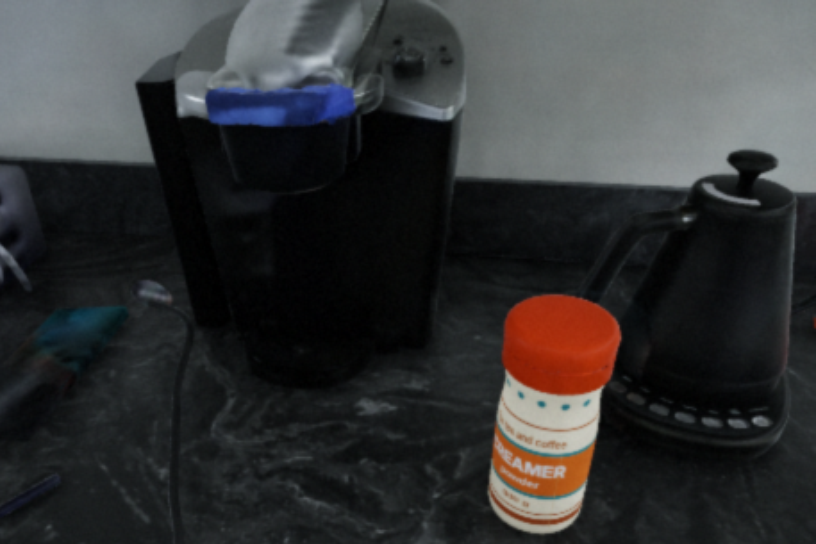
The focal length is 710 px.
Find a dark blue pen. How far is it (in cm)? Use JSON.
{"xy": [25, 498], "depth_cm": 56.9}
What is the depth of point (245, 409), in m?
0.665
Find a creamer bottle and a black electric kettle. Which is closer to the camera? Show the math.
Creamer bottle: at (543, 498), depth ≈ 50.8 cm
Black electric kettle: at (697, 337), depth ≈ 58.6 cm
Depths: 50.8 < 58.6
Closer: creamer bottle
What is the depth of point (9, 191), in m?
0.855
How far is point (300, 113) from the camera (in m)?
0.472
